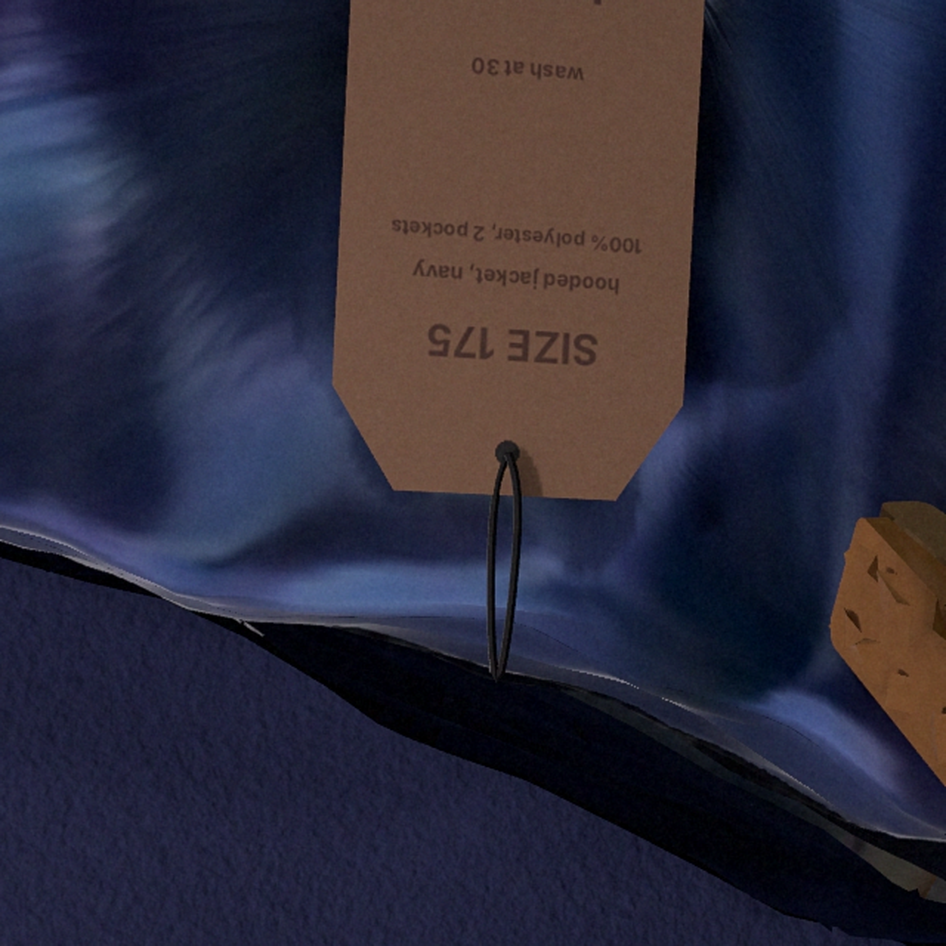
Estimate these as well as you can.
the spot at (566, 286) ahead of fingertips along the gripper's pointing direction:
83 mm
the spot at (917, 59) ahead of fingertips along the gripper's pointing direction:
116 mm
the spot at (383, 460) ahead of fingertips along the gripper's pointing direction:
71 mm
the spot at (566, 286) side relative to gripper (left/right):
Right
sideways offset of the spot at (383, 460) from fingertips:
Left 3 mm
the spot at (566, 286) vertical offset from gripper line, end-effector frame:
Up 7 mm
offset from gripper axis to the spot at (917, 59):
Right 103 mm, up 43 mm
